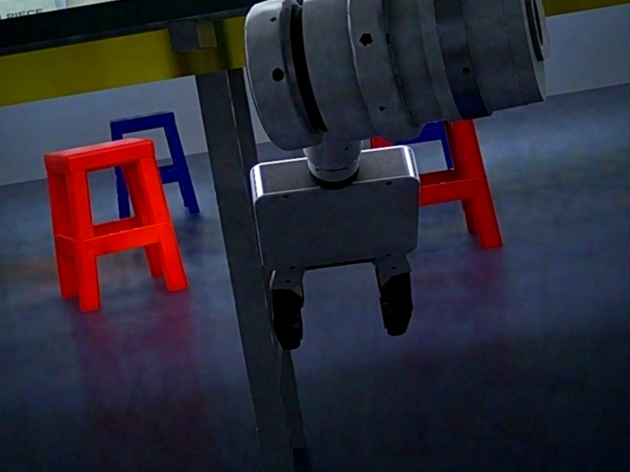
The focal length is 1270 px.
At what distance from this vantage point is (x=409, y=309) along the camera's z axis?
1.356 m

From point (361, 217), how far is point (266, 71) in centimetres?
53.5

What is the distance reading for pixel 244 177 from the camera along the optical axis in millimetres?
1650

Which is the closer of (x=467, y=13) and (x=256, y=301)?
(x=467, y=13)

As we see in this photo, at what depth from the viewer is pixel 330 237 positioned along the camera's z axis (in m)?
1.222

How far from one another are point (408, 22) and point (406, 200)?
1.768 ft

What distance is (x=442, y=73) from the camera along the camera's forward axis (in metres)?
0.655

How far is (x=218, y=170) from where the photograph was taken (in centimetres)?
164.0

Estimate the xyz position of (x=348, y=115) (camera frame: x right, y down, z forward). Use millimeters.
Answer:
(18, -64, 678)

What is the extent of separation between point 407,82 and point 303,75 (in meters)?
0.057

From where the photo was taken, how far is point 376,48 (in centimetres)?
65.3

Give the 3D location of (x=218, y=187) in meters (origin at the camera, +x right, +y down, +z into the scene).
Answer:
(-0.124, -0.063, 1.643)

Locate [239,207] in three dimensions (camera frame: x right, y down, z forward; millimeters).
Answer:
(-98, -37, 1648)

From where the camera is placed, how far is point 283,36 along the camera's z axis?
67.9 centimetres

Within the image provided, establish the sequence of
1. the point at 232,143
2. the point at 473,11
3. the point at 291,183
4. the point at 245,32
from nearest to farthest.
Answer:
the point at 473,11
the point at 245,32
the point at 291,183
the point at 232,143

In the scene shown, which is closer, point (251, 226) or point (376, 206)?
point (376, 206)

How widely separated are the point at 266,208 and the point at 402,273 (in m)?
0.195

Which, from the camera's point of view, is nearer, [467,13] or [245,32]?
[467,13]

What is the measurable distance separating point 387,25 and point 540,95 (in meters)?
0.089

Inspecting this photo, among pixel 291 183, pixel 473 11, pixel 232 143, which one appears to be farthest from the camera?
pixel 232 143

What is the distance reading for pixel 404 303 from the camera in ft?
4.411

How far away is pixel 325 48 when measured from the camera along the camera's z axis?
66.6 cm

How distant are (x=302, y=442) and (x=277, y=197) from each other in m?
1.045
